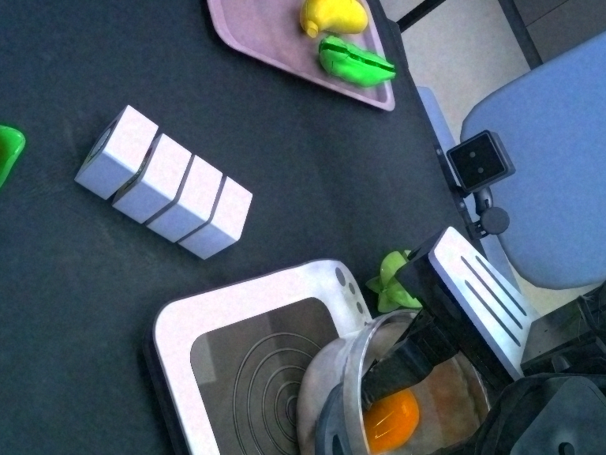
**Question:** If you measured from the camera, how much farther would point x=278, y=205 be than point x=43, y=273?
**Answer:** Close to 138mm.

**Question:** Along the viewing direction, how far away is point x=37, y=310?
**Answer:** That's 271mm.

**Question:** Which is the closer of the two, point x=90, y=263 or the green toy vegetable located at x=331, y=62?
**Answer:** Point x=90, y=263, it seems.

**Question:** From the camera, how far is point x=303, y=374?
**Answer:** The depth is 331mm.

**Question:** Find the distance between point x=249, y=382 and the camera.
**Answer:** Somewhere near 303mm.

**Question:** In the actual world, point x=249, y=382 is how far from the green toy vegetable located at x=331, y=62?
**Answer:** Just about 309mm.

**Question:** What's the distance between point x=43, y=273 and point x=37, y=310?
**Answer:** Best guess: 19mm.

